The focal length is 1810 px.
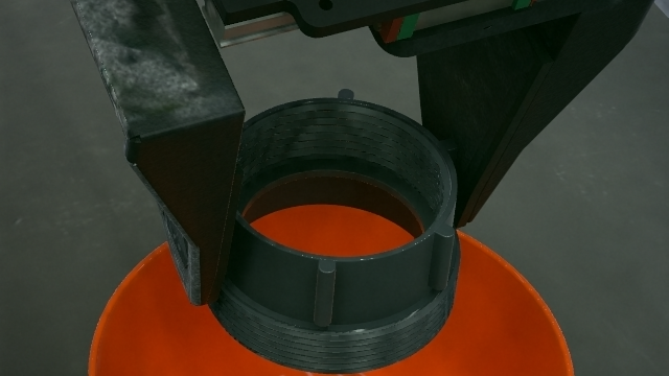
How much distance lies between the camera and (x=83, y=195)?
0.543 m

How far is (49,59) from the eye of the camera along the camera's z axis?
0.589 m

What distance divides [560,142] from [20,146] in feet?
0.556

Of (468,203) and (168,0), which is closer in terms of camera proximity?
(168,0)

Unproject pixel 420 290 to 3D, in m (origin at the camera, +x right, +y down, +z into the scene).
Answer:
(0.018, 0.022, 0.378)

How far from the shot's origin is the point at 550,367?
17.10 inches

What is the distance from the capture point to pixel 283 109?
1.295 feet

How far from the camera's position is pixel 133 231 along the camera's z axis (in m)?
0.534

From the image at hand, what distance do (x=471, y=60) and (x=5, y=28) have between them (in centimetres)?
26.5

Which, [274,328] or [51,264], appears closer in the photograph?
[274,328]

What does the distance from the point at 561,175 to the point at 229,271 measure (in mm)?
206

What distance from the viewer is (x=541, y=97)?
36.2 centimetres

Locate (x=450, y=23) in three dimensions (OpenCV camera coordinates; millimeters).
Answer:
(21, -30, 326)

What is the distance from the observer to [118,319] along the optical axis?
17.11 inches

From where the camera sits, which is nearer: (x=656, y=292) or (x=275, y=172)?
(x=275, y=172)

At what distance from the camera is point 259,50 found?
59.9 centimetres

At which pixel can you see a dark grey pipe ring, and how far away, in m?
(298,162), 0.407 m

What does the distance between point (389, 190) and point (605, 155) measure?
0.600 ft
